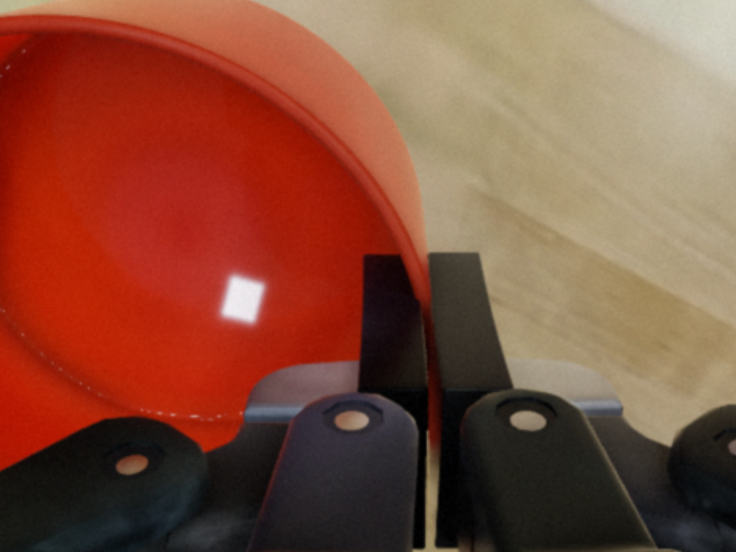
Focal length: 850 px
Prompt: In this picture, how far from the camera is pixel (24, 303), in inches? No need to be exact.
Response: Roughly 6 in.

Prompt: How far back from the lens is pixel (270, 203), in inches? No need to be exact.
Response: 6 in, roughly.

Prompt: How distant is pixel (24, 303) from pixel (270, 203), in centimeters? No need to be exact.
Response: Somewhere around 5 cm.

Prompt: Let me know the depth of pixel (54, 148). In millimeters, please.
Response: About 147 mm from the camera.

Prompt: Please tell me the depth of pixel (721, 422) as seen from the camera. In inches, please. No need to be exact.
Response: Maybe 3 in.

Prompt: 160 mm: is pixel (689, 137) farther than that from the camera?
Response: Yes

